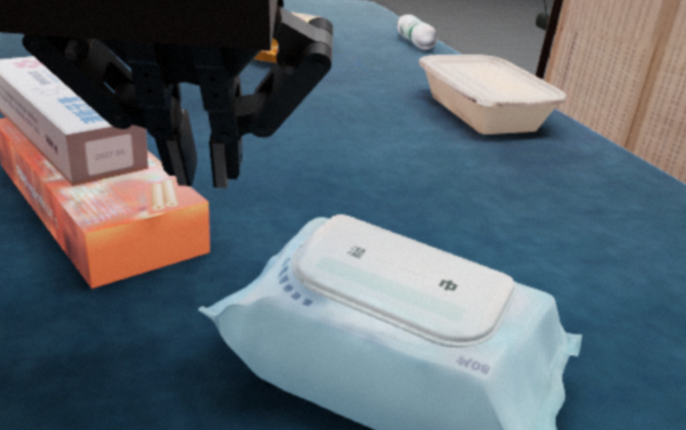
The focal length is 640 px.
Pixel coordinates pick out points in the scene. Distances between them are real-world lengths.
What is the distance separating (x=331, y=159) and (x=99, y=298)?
0.295m

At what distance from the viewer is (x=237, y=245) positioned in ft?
1.622

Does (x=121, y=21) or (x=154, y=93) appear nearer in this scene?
(x=121, y=21)

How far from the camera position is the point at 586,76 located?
1677 mm

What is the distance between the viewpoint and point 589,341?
426 mm

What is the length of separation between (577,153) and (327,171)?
29.6cm

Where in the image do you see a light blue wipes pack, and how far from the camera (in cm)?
(358, 310), 32.5 cm

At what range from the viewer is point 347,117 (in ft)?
2.498

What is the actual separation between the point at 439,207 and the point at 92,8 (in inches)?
17.14

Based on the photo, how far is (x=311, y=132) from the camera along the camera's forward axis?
711 millimetres

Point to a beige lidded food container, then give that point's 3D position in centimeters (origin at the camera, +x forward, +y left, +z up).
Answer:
(480,120), at (73.9, -15.8, 10.8)

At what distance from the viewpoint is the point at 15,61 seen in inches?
22.67

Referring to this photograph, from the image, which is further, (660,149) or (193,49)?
(660,149)

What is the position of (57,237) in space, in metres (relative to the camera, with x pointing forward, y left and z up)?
(0.472, 0.208, -0.017)

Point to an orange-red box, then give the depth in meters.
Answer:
(111, 209), 0.440 meters

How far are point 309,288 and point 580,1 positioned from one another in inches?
64.63

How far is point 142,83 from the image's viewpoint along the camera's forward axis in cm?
27.6

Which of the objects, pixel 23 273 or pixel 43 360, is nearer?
pixel 43 360

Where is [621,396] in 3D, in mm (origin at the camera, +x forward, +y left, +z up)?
(383, -166, -108)

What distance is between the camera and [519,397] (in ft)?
1.008
